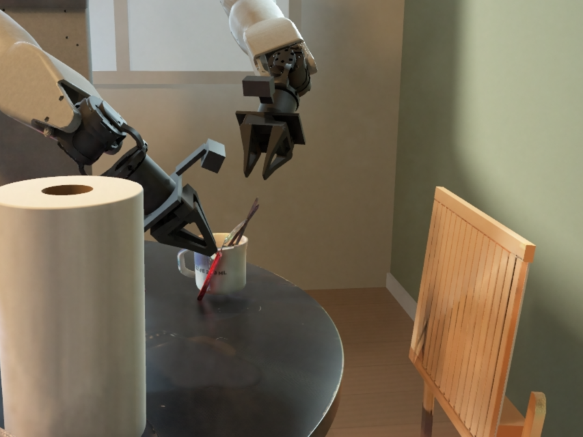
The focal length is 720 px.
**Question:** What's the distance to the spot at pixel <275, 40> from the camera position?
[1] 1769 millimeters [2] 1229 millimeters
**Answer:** 2

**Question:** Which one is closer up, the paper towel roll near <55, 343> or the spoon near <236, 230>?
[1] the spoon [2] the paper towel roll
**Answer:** 2

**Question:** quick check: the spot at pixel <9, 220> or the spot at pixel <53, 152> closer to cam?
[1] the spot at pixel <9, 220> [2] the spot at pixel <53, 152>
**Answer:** 1

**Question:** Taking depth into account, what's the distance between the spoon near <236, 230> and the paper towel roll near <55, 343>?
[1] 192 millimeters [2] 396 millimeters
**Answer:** 2

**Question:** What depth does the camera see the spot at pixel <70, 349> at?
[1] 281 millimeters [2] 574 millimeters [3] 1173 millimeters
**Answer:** 2

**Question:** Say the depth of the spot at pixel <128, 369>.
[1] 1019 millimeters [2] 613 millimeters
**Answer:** 2

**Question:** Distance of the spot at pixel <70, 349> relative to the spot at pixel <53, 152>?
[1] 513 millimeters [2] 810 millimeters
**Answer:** 2

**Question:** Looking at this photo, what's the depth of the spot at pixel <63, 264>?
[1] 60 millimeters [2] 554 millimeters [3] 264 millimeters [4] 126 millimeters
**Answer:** 2

